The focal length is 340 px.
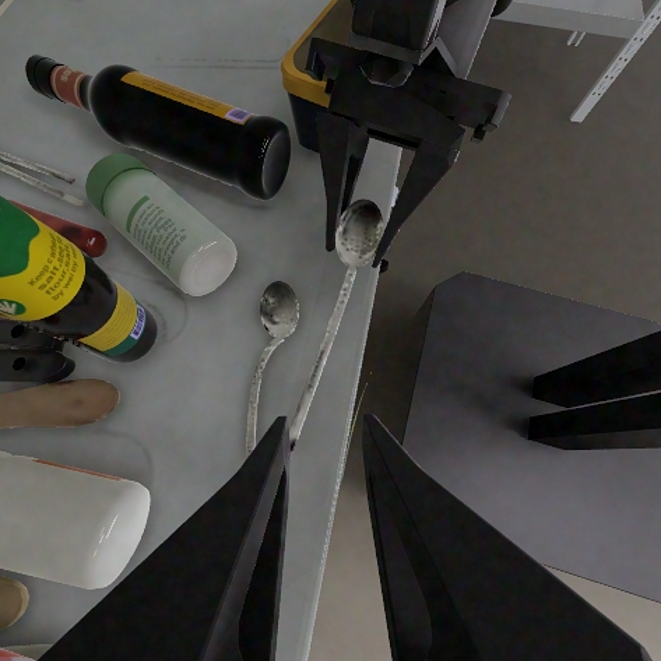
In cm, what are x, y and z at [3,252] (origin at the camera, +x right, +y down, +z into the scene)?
(-13.7, -3.2, 14.2)

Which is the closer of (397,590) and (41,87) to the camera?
(397,590)

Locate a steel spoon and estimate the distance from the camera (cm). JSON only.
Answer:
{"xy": [278, 310], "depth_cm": 27.7}

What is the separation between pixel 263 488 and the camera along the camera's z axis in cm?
6.8

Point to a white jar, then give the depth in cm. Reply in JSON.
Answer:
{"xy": [10, 530], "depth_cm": 17.5}

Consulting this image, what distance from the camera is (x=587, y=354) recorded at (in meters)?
0.820

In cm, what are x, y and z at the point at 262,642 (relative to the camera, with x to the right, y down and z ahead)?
(-1.5, 7.0, 7.5)

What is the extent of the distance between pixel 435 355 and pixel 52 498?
0.740 m

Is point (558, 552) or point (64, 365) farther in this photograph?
point (558, 552)

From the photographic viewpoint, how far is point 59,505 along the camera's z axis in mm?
182

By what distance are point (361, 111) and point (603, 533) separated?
90.2 cm

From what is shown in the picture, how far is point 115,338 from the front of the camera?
0.222m

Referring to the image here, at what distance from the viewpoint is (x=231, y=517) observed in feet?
0.194

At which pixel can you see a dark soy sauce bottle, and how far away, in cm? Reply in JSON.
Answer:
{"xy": [143, 99], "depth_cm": 27.7}

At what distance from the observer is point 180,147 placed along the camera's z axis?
283 mm

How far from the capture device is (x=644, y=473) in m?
0.730

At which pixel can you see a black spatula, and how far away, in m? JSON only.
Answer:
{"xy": [56, 362], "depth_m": 0.248}

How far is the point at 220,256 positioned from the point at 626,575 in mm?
938

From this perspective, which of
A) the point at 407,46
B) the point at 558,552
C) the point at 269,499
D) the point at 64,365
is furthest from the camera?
the point at 558,552

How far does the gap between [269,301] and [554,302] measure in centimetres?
84.7

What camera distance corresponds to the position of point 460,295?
864 mm
